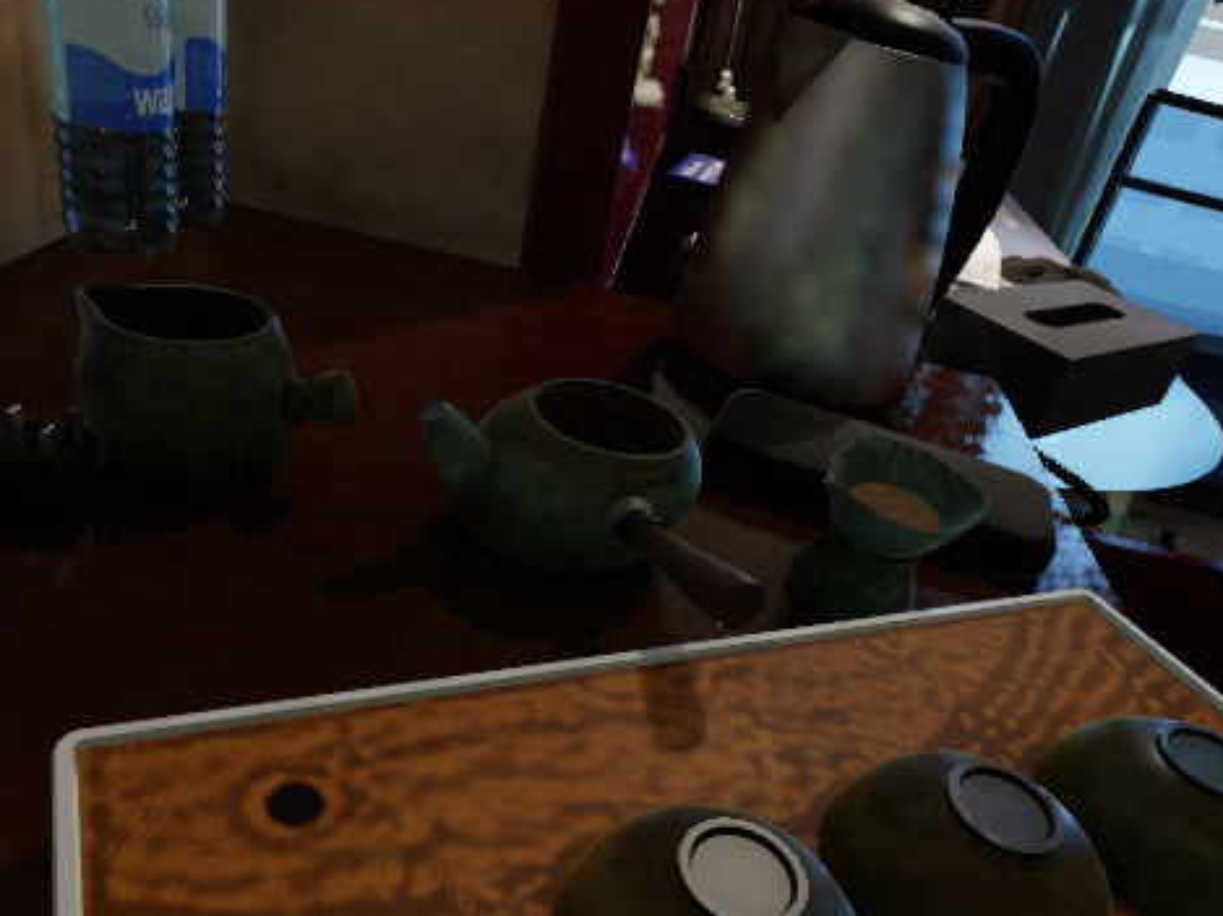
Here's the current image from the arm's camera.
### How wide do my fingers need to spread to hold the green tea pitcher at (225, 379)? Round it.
10 cm

